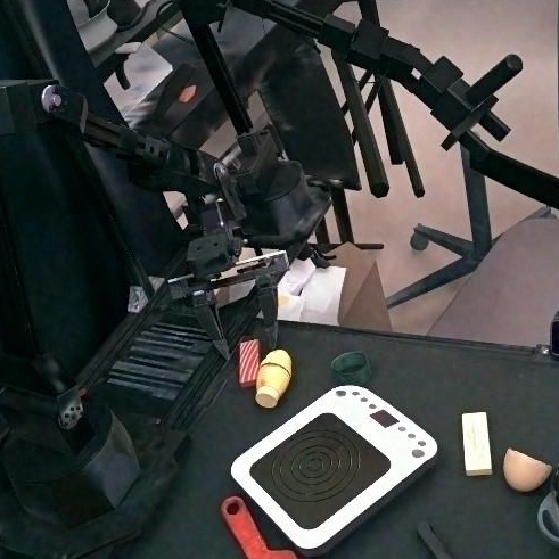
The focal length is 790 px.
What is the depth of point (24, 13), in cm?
97.0
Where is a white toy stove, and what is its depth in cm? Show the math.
Pixel: (307, 490)
Edges: (267, 517), (398, 411)
Size in pixels = sqrt((398 - 267)**2 + (517 - 411)**2) = 169 px
True size ~ 18.1 cm
Depth = focal length * true size / size in pixels = 790 * 18.1 / 169 = 84.6 cm
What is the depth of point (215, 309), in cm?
102.0
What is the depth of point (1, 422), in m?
0.93
